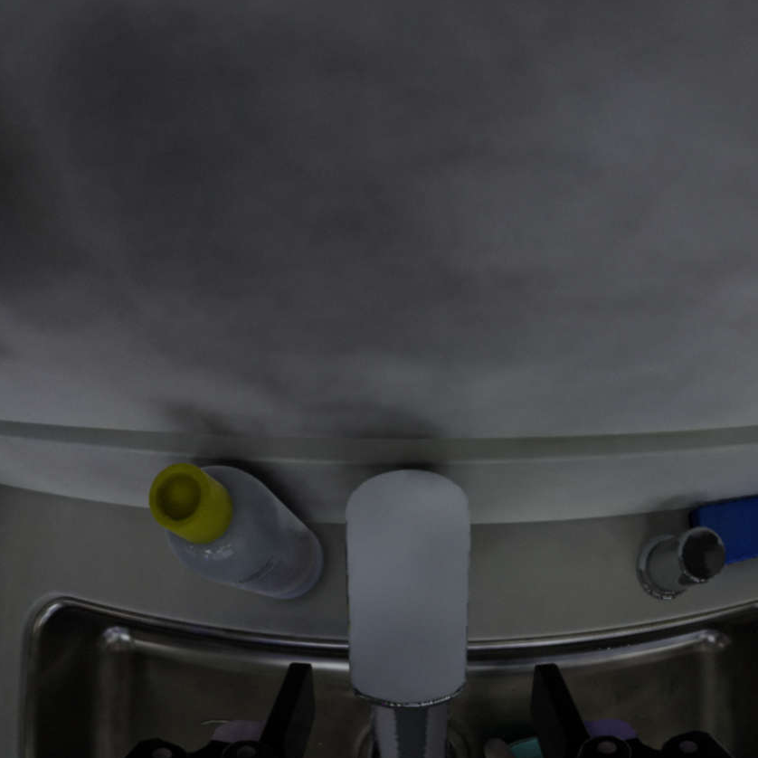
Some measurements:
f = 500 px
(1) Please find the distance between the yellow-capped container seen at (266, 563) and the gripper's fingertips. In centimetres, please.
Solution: About 13.5 cm
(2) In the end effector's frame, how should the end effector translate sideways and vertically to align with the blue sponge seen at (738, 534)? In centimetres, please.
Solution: Right: 27.6 cm, then down: 4.8 cm
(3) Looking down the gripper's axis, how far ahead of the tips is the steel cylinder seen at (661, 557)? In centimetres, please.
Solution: About 19.6 cm
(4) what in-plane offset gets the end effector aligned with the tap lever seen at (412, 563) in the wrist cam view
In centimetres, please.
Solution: Left: 0.3 cm, then up: 2.1 cm
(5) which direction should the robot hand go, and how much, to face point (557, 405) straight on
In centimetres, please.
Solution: Right: 6.5 cm, then up: 7.9 cm
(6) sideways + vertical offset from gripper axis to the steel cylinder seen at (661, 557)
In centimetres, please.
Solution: Right: 18.7 cm, then down: 4.9 cm
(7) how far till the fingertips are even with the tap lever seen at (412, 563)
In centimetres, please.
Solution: About 5.2 cm
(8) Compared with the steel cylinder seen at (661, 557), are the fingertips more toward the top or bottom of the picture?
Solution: Bottom
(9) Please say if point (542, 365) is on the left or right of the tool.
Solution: Right
